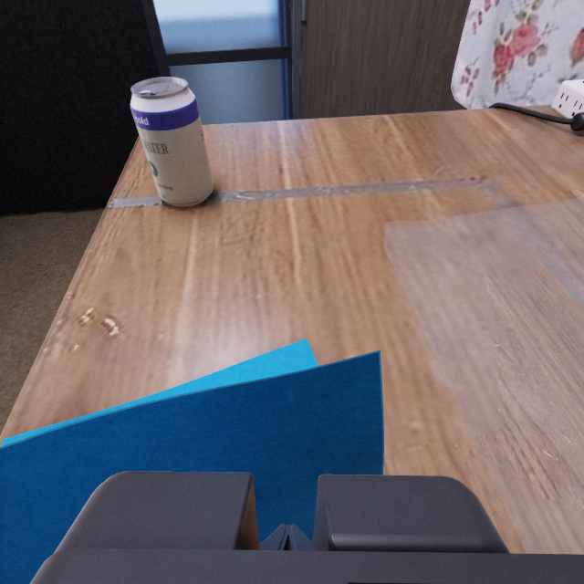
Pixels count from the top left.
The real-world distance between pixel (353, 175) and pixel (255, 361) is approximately 302mm.
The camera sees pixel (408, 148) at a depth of 521mm.
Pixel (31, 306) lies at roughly 1488mm from the camera.
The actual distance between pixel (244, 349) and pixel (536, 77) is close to 742mm.
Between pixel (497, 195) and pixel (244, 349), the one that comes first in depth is pixel (244, 349).
